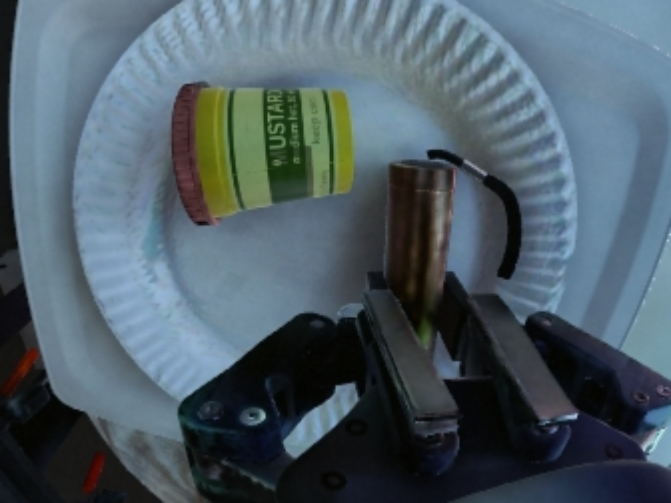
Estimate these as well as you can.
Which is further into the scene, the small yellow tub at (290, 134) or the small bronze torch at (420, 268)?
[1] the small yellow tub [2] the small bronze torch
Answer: [2]
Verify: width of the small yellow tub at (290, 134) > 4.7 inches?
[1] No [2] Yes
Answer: [1]
